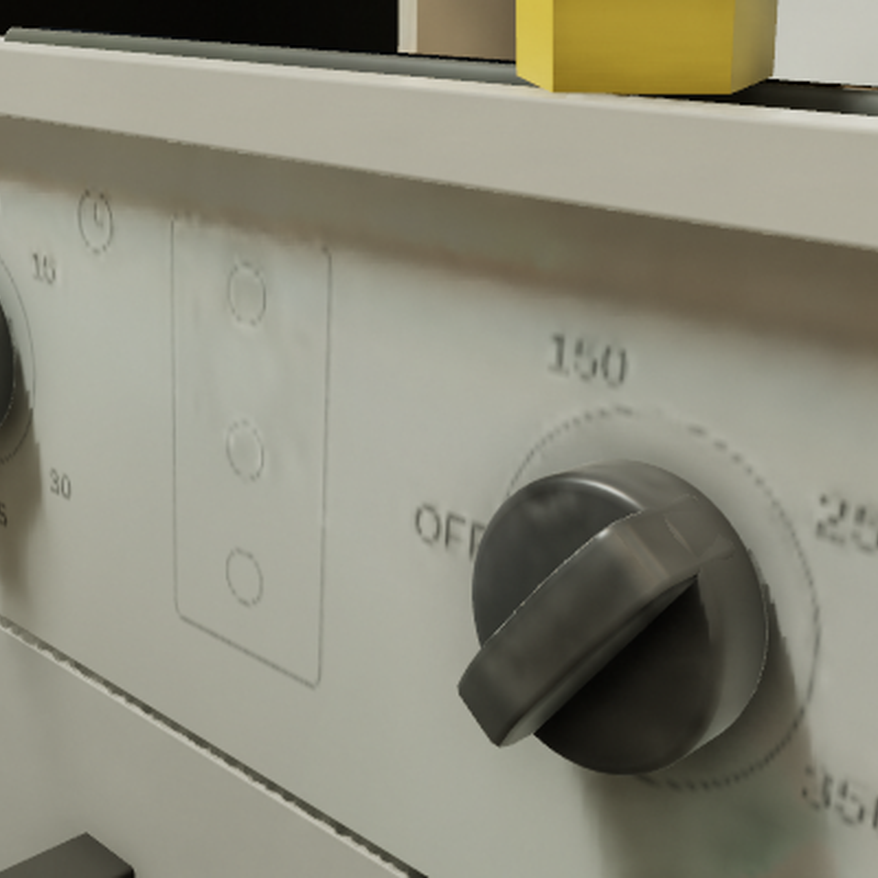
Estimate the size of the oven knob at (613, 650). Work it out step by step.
Physical size ≈ 4.1 cm
Endpoints: (597, 772), (639, 461)
Size in the image = sqrt((639 - 597)^2 + (772 - 461)^2) = 314 px
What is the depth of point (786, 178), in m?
0.137
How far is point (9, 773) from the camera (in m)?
0.305
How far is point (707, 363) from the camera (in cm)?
15.8
